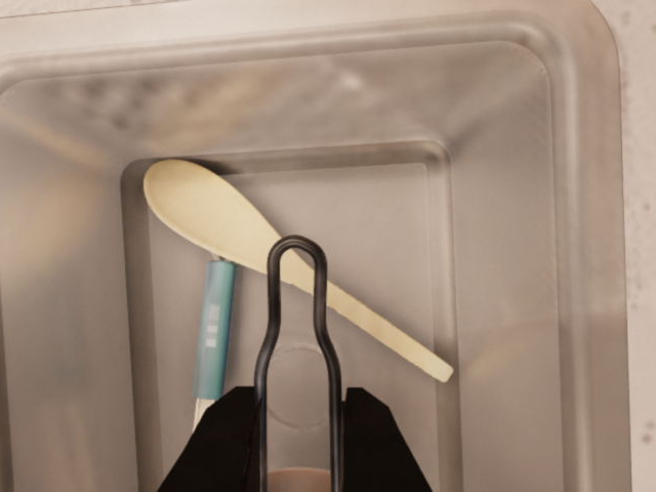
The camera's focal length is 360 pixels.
What's the distance to the metal pot at (305, 483) from the camera position? The distance between the lens and the metal pot at (305, 483) is 0.102 metres.
how far away is the metal pot at (305, 483) from the point at (398, 483) Measured in 3D, the distance from the point at (398, 483) to the metal pot at (305, 483) is 0.048 metres.
Pick the farther one: the point at (200, 464) or the teal-handled utensil at (215, 333). Given the point at (200, 464) and the teal-handled utensil at (215, 333), the farther one from the lens is the teal-handled utensil at (215, 333).
